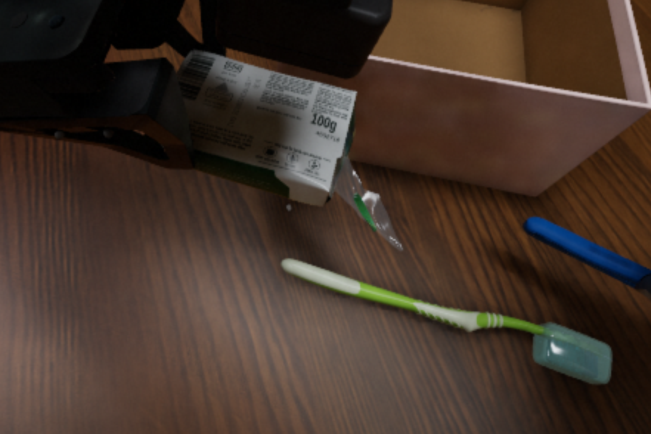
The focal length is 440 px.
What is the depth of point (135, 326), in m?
0.253
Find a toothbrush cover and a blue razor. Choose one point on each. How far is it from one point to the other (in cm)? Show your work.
Toothbrush cover: pixel (572, 355), depth ≈ 23.5 cm
Blue razor: pixel (570, 242), depth ≈ 23.2 cm
Gap across the image ≈ 6.1 cm
Depth gap = 23.5 - 23.2 = 0.3 cm
Distance = √(gap across the image² + depth gap²) = √(6.1² + 0.3²) = 6.1 cm
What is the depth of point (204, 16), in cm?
19.0
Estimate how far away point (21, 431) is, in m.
0.227
